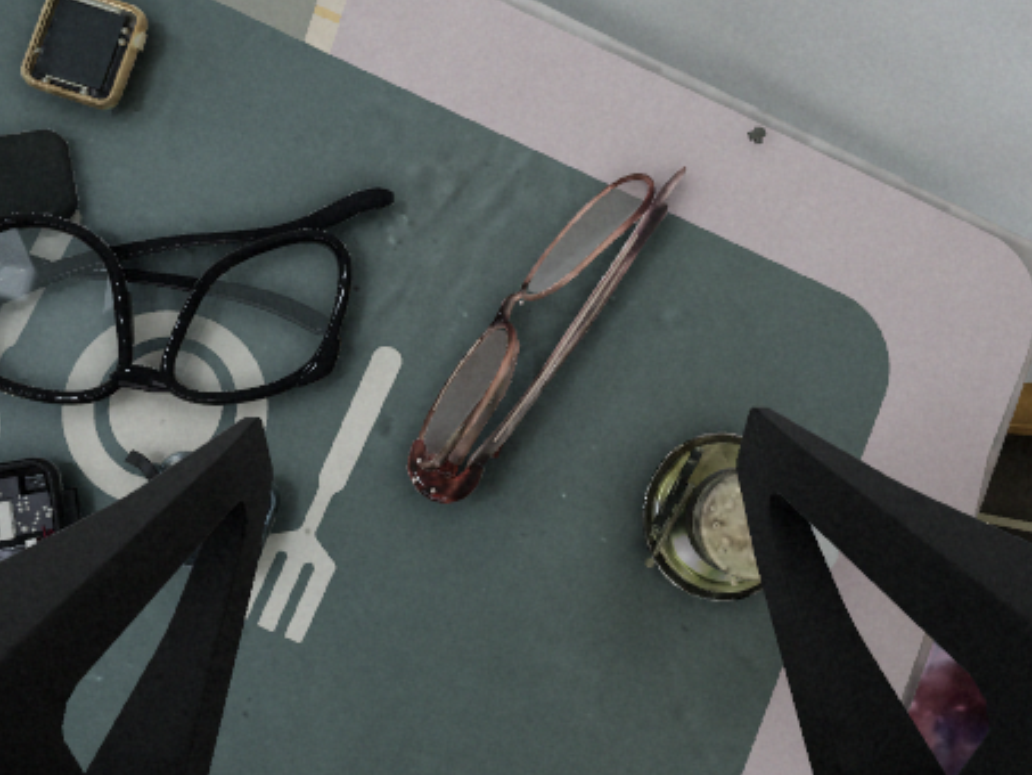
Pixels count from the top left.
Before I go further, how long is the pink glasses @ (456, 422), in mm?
About 149 mm, I think.
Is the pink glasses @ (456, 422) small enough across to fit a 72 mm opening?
Yes.
